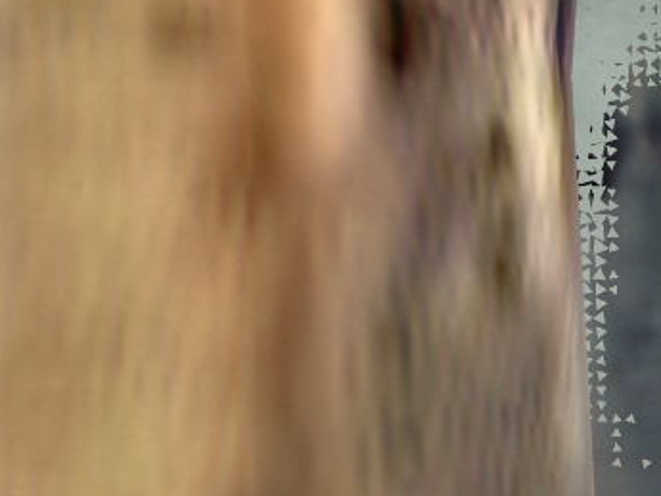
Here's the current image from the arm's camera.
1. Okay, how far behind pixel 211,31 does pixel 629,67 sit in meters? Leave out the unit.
0.121
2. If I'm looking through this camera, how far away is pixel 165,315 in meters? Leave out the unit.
0.046
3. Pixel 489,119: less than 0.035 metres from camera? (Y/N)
N
